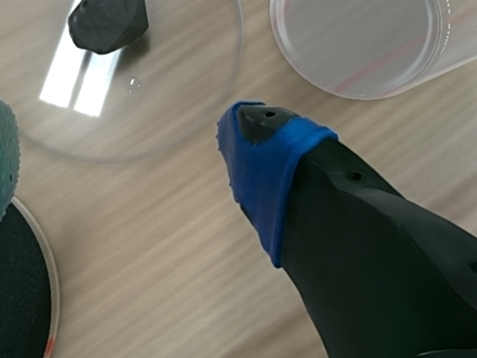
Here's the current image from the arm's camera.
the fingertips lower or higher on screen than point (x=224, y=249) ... higher
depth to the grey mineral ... 16.5 cm
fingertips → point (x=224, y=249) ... 6.9 cm
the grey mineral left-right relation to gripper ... left
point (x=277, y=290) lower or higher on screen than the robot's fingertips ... lower
